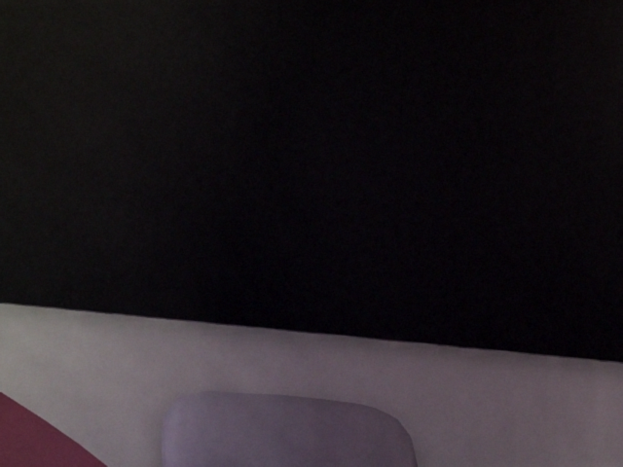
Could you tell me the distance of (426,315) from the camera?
5.4 centimetres

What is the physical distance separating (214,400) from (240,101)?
3.0 cm

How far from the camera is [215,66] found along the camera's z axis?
4.9 cm

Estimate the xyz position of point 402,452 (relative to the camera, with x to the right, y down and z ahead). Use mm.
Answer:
(9, 21, 61)

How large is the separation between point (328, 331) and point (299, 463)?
1.5 cm

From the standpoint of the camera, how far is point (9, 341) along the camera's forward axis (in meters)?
0.065

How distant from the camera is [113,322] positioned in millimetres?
62

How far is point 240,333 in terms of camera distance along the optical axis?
0.060 metres

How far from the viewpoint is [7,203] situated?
0.057 metres

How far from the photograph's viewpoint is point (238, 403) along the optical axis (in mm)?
63

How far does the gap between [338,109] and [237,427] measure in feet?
0.107

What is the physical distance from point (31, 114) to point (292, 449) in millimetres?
38

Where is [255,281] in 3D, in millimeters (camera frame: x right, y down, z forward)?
(-5, 4, 56)

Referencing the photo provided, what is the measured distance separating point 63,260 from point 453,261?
3.4cm

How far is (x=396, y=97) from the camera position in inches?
1.89

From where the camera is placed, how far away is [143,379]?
0.064m

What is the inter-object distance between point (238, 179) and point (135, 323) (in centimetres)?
1.9

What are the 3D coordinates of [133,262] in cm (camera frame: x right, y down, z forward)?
(-1.6, 0.3, 5.7)
